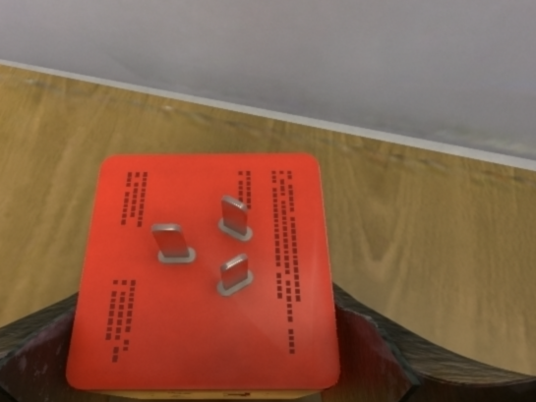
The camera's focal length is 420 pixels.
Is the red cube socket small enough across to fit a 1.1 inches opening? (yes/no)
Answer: No.
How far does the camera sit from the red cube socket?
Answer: 3.8 inches from the camera.
